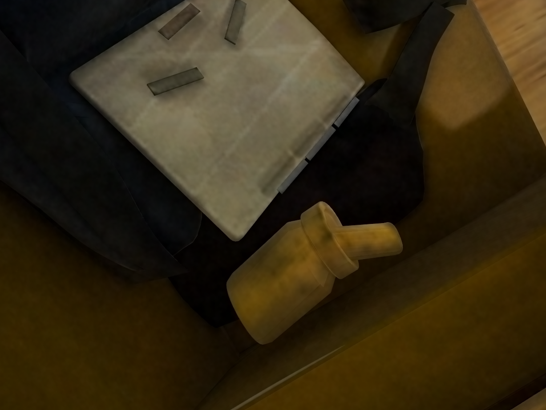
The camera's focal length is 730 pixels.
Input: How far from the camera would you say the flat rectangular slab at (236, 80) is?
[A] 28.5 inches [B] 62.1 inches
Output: A
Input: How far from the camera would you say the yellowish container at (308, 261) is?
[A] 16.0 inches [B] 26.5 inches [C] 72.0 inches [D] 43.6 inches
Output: B
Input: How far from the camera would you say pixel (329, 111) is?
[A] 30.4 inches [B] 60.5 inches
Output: A
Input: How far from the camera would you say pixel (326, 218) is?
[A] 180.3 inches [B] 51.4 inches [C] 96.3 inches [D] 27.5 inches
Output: D
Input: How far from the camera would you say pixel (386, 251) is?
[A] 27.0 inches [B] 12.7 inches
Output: A
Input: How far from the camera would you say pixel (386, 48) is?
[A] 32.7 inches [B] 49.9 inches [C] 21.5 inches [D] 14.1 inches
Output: A
